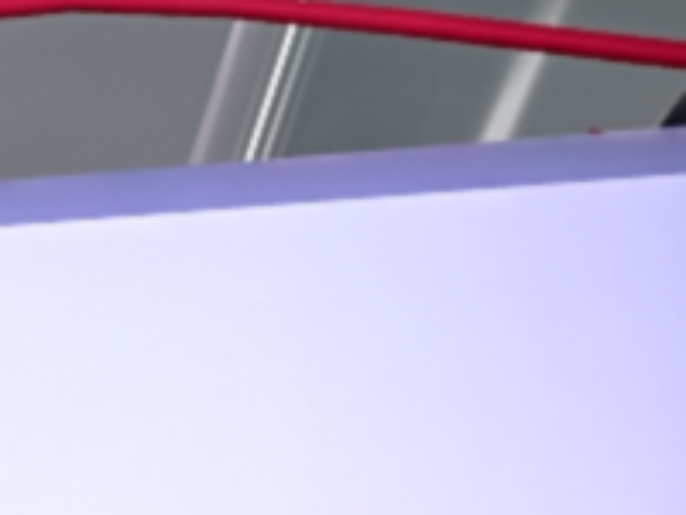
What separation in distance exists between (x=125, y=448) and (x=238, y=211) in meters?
0.010

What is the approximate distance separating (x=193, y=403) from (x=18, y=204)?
1.1 centimetres

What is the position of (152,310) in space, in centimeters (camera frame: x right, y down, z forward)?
(-0.7, 0.2, 7.8)

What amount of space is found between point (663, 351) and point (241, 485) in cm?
1.7

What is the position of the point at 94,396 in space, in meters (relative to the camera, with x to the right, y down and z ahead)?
(-0.009, 0.005, 0.077)

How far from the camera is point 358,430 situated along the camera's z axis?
0.078m

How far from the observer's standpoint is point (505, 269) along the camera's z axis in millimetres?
80

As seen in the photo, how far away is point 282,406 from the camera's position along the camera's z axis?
7.8cm

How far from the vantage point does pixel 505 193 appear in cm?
8.1

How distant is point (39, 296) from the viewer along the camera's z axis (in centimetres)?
7.7

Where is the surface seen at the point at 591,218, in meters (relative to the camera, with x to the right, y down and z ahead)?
(0.010, -0.002, 0.081)

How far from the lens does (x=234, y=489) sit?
0.254 ft

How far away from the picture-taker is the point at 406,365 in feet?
0.258

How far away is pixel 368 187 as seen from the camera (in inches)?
3.18

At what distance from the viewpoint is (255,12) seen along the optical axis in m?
0.129
